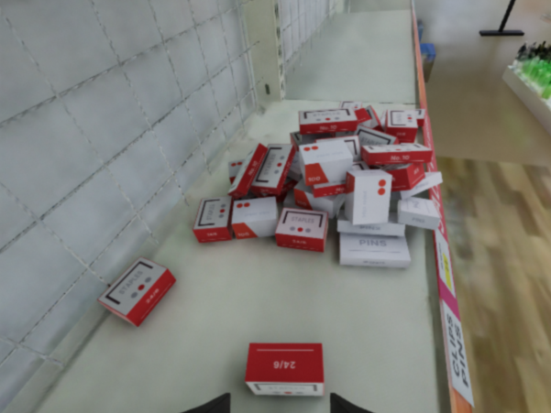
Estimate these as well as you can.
The TCP must translate sideways to align with the white box at column 377, row 187, by 92 millimetres right.
Getting the fingertips onto the red white box at column 270, row 360 requires moving 7 millimetres left, 11 millimetres up and 28 millimetres forward.
The surface at column 307, row 244 sits 154 millimetres from the gripper's fingertips.
To face the surface at column 250, row 170 head-on, the hand should translate 41 millimetres left and 171 millimetres up.
With respect to the fingers, the surface at column 140, row 299 is located on the left.
